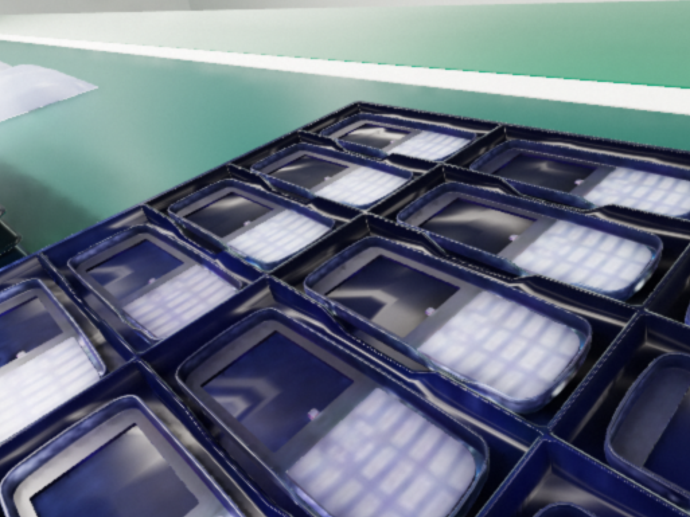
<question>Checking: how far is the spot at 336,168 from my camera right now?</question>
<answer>The spot at 336,168 sits about 36.2cm away.</answer>
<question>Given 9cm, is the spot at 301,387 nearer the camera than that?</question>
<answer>no</answer>
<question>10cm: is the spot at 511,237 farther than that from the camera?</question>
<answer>yes</answer>
